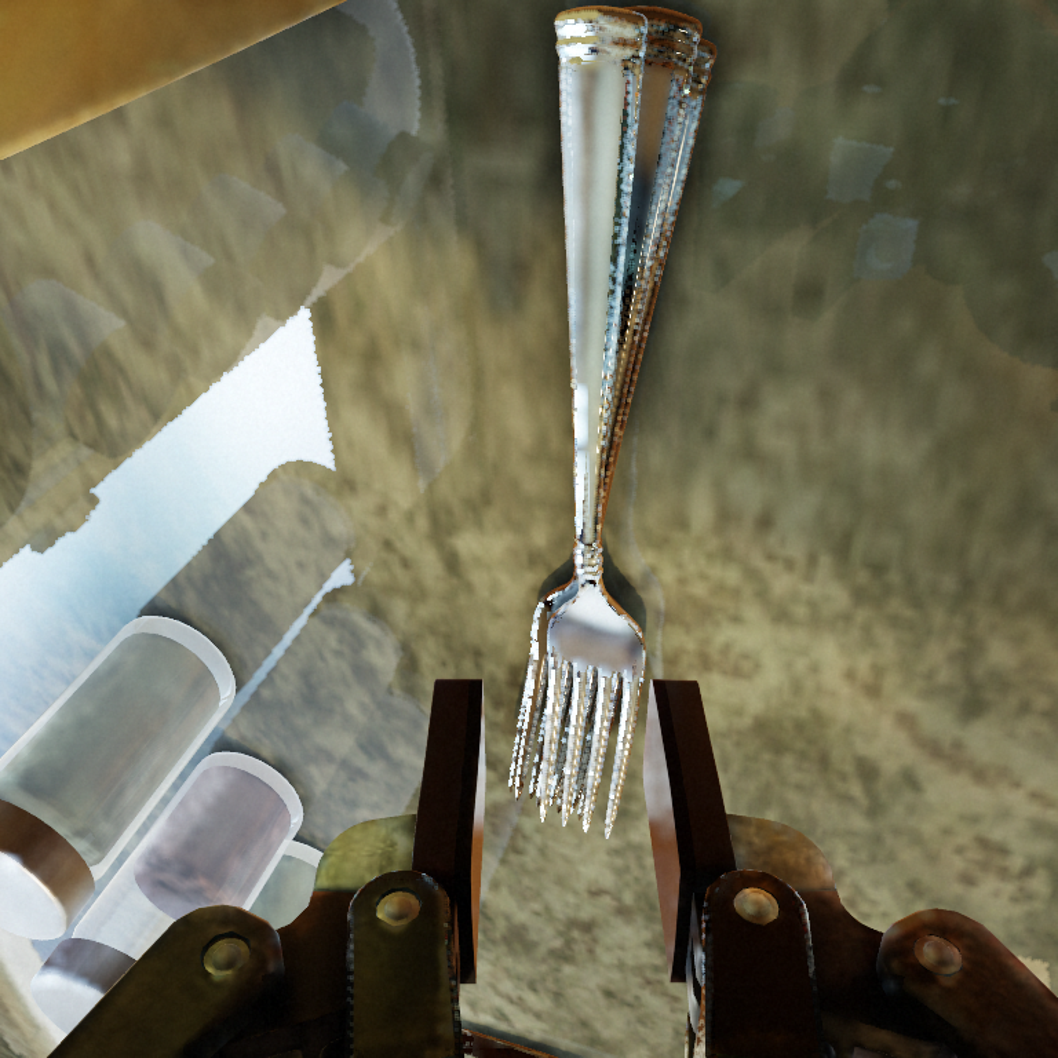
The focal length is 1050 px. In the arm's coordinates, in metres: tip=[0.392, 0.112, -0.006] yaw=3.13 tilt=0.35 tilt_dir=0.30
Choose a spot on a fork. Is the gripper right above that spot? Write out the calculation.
Fork: pixel (591, 145)
Where the gripper would land: (686, 433)
Error right in the image ≈ -0.021 m
Error up in the image ≈ 0.063 m
Image right, in the arm's axes = (cos(yaw), sin(yaw)) = (cos(3.13), sin(3.13)) = (-1.000, 0.012)
Image up, in the arm's axes = (-sin(yaw), cos(yaw)) = (-0.012, -1.000)
Move = error right × image right + error up × image up = -0.021 × (-1.000, 0.012) + 0.063 × (-0.012, -1.000) = (0.020, -0.063) m
New position = tip + move = (0.392, 0.112) + (0.020, -0.063) = (0.412, 0.049) m
Distance to move = √(0.020² + (-0.063)²) = 0.066 m
Lined up (within 0.02 m)? 0.066 ≥ 0.02, so no
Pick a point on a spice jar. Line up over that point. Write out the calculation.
Spice jar: pixel (168, 703)
Where the gripper would land: (686, 433)
Error right in the image ≈ -0.139 m
Error up in the image ≈ -0.105 m
Image right, in the arm's axes = (cos(yaw), sin(yaw)) = (cos(3.13), sin(3.13)) = (-1.000, 0.012)
Image up, in the arm's axes = (-sin(yaw), cos(yaw)) = (-0.012, -1.000)
Move = error right × image right + error up × image up = -0.139 × (-1.000, 0.012) + (-0.105) × (-0.012, -1.000) = (0.140, 0.103) m
New position = tip + move = (0.392, 0.112) + (0.140, 0.103) = (0.532, 0.215) m
Distance to move = √(0.140² + 0.103²) = 0.174 m
Already lined up (within 0.02 m)? 0.174 ≥ 0.02, so no
